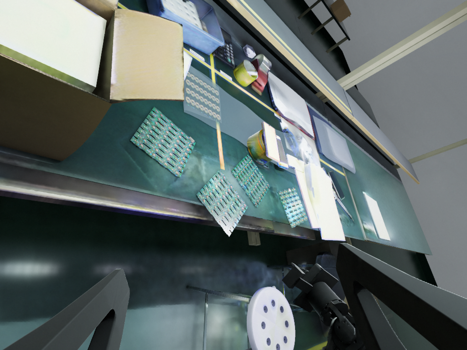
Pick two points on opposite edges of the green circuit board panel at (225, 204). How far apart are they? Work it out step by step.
Real size ~ 13.6 cm
Opposite edges: (207, 182), (238, 221)
Apparent size = sqrt((238 - 207)**2 + (221 - 182)**2) = 50 px
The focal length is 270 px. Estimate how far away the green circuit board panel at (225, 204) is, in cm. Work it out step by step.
Distance = focal length * real size / apparent size = 270 * 13.6 / 50 = 73.4 cm
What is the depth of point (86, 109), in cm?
33.5
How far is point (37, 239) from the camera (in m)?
1.03
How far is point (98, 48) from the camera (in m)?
0.38
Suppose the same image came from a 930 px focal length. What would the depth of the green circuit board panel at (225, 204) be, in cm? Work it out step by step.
Distance = focal length * real size / apparent size = 930 * 13.6 / 50 = 253.0 cm
